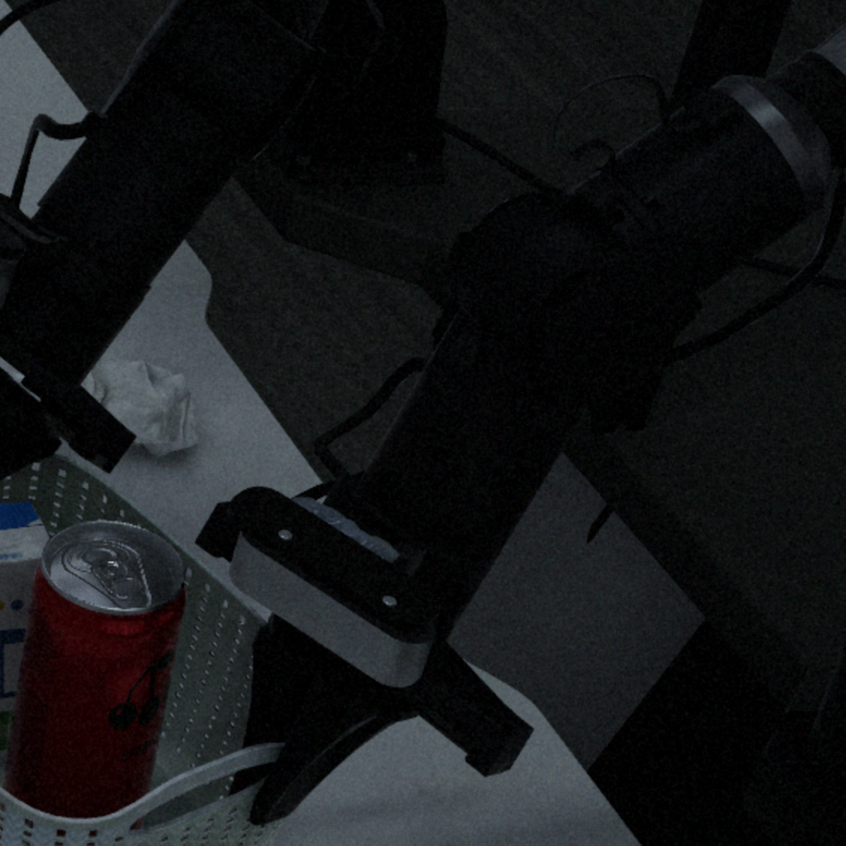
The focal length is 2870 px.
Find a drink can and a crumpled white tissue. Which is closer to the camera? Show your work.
Drink can: at (98, 608), depth ≈ 103.1 cm
Crumpled white tissue: at (151, 411), depth ≈ 147.5 cm
Depths: 103.1 < 147.5
Closer to the camera: drink can
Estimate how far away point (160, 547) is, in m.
1.070
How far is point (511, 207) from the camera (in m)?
1.004
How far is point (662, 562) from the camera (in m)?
1.478
